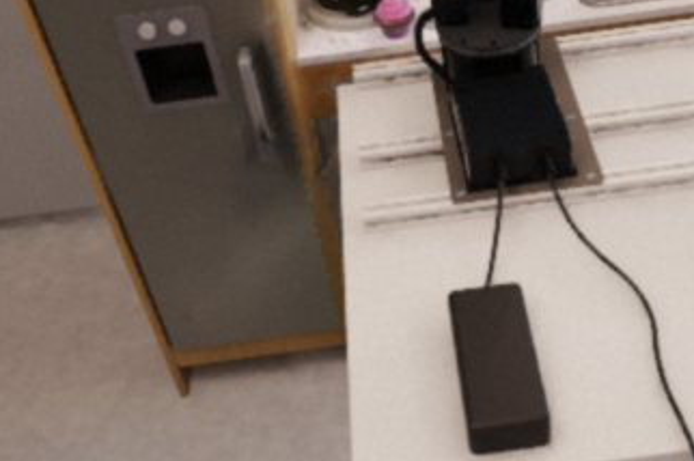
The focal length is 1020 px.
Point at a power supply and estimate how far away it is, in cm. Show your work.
Pixel: (503, 397)
Edge pixels: (457, 374), (538, 363)
Size in the image = √((538 − 457)² + (374 − 363)²) = 82 px
True size ≈ 5.7 cm
Depth = focal length × true size ÷ size in the image = 1020 × 5.7 ÷ 82 = 70.9 cm
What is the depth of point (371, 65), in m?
1.047
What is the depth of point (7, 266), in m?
1.911
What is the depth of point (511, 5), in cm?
91.0
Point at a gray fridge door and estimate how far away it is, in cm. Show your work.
Pixel: (143, 85)
Edge pixels: (101, 169), (290, 124)
Size in the image = √((290 − 101)² + (169 − 124)²) = 194 px
True size ≈ 25.4 cm
Depth = focal length × true size ÷ size in the image = 1020 × 25.4 ÷ 194 = 133.5 cm
